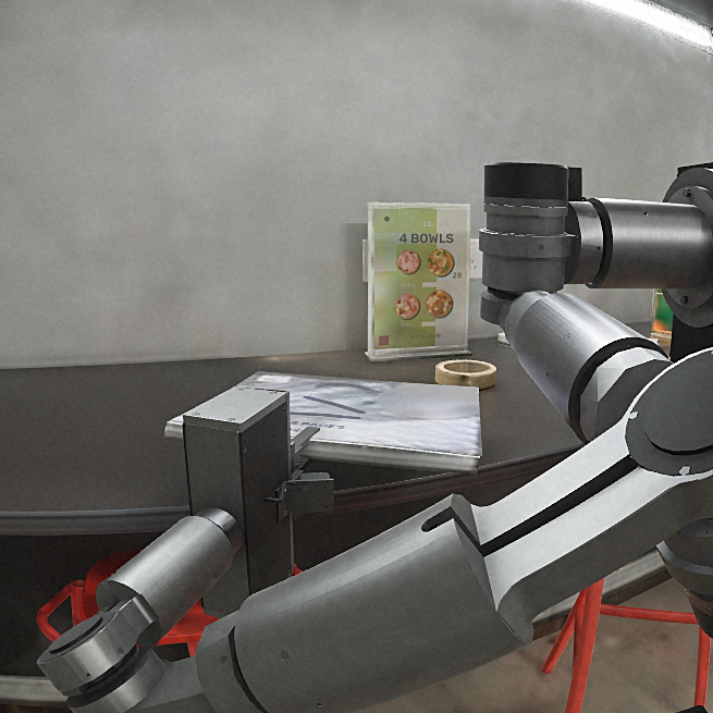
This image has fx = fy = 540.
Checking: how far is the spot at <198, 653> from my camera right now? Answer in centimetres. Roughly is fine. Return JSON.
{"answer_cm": 18}
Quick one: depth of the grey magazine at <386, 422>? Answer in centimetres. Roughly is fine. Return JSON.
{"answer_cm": 54}
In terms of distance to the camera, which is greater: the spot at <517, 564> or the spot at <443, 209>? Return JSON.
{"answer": "spot at <443, 209>"}
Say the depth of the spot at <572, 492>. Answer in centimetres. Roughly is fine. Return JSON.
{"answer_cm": 16}
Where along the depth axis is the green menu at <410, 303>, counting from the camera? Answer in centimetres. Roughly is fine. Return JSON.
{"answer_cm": 106}
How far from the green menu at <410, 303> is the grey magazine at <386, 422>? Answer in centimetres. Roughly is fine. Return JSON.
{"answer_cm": 56}
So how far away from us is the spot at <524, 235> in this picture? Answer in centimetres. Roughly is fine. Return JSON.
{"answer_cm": 41}
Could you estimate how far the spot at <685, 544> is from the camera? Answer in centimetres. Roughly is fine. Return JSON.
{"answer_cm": 15}
